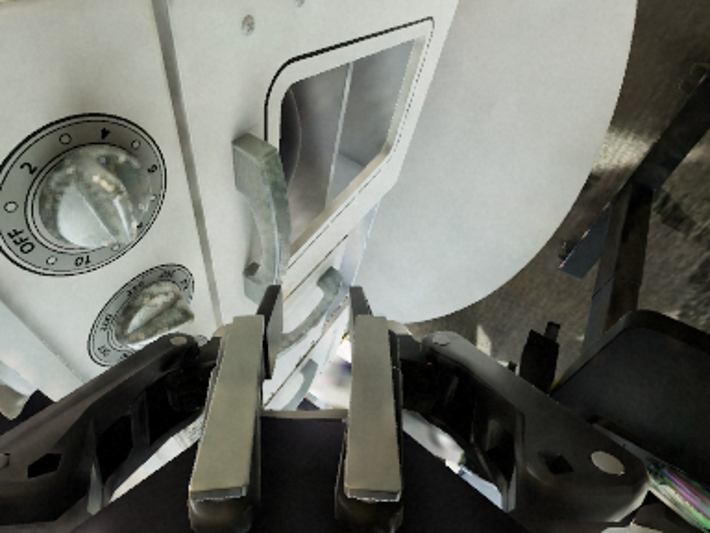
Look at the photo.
[INFO] estimated 3D distance, the spot at (431, 385) to the spot at (78, 45) (m): 0.13
[INFO] d(the spot at (84, 110), the spot at (306, 424)) (m): 0.11
[INFO] the spot at (78, 210) range from camera (m): 0.11
